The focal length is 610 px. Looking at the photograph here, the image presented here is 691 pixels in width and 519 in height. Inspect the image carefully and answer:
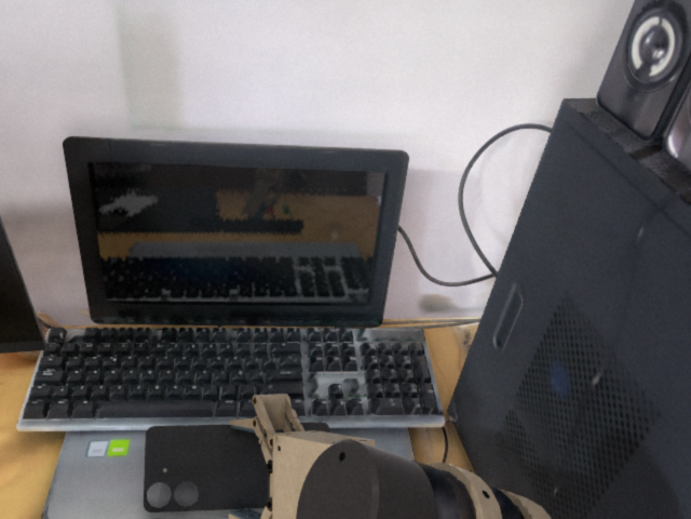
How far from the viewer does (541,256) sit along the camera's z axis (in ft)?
1.711

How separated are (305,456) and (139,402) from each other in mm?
270

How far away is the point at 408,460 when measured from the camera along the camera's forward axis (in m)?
0.276

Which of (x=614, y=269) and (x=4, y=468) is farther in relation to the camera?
(x=4, y=468)

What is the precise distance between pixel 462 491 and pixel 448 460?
406 millimetres

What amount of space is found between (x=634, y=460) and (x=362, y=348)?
0.342 m

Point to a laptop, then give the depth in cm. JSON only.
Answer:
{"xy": [198, 210], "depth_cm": 67.2}

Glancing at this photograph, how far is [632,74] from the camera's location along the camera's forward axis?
44.0 cm

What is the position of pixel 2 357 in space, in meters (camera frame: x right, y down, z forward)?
(-0.409, 0.117, 0.716)

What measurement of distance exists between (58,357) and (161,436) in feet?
0.602

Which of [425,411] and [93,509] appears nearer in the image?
[93,509]

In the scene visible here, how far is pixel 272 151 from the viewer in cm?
64.7

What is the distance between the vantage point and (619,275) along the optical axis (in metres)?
0.433

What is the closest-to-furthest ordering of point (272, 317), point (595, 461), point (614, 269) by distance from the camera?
point (614, 269) < point (595, 461) < point (272, 317)

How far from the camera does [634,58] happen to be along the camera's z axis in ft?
1.432

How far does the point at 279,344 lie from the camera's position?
0.706 m

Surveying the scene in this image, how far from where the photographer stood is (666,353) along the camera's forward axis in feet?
1.297

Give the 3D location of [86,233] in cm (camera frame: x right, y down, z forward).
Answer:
(-29.0, -3.0, 67.6)
